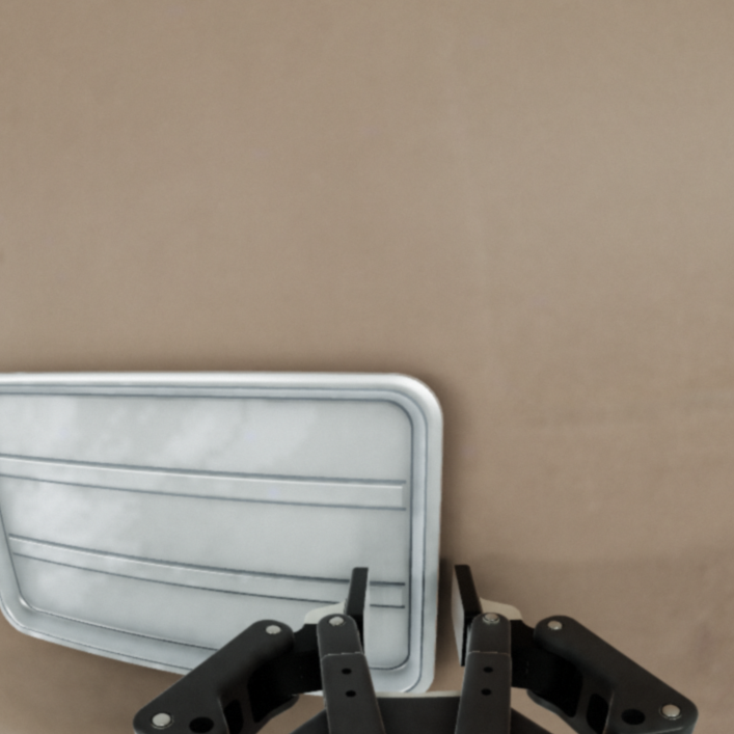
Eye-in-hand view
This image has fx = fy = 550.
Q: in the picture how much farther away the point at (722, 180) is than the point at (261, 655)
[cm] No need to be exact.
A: About 4cm.
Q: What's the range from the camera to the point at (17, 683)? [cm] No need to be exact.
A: 26cm, roughly.
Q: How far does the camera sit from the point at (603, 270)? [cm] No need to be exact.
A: That's 18cm.
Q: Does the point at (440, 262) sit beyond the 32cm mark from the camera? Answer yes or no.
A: No.
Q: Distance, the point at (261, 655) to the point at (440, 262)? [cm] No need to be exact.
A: It comes to 14cm.
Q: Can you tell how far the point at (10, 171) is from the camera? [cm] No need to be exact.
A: 21cm, roughly.
